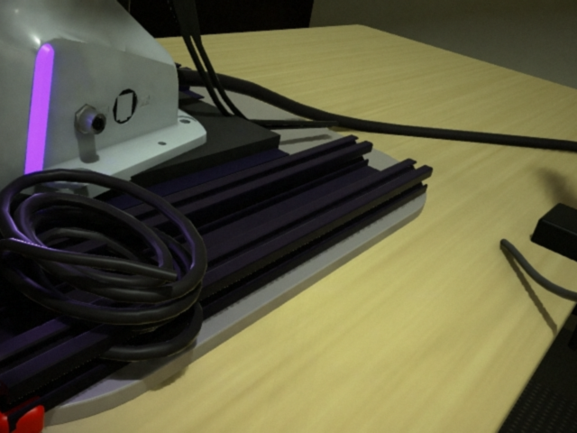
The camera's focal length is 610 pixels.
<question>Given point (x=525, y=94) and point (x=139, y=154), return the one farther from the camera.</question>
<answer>point (x=525, y=94)</answer>
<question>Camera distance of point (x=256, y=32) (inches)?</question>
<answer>43.9</answer>
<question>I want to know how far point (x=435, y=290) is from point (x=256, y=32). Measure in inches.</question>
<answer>31.6</answer>
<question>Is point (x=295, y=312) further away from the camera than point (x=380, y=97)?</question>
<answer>No</answer>
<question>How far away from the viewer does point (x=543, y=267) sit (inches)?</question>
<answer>19.3</answer>
